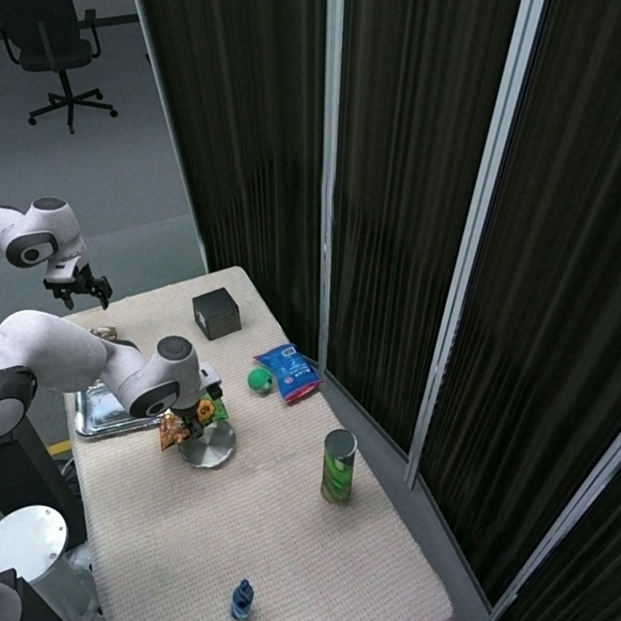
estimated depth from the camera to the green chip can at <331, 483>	122 centimetres.
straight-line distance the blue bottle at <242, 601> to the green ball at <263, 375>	57 centimetres.
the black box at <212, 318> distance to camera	159 centimetres.
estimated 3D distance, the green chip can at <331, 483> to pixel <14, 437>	82 centimetres.
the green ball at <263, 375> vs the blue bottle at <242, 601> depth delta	43 centimetres.
